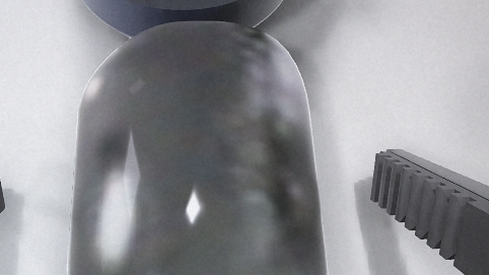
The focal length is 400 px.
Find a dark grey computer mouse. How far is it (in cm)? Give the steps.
Location: (202, 169)
Opposite edges: (71, 201), (320, 201)
Span in pixels = 320 - 71 = 249 px
Real span ≈ 5.6 cm
Depth = focal length * real span / span in pixels = 400 * 5.6 / 249 = 9.0 cm
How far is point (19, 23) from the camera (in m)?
0.126
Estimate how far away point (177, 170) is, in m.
0.083
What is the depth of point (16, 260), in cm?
10.5
